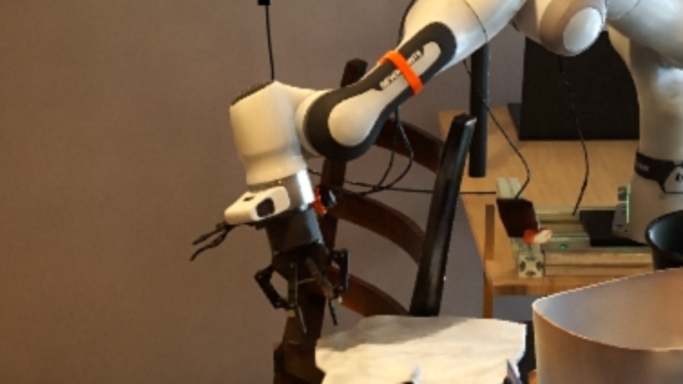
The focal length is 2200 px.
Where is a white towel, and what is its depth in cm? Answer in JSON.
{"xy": [433, 361], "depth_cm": 313.1}
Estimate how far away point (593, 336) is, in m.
2.554
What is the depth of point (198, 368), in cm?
452.8
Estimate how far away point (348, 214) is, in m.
3.591
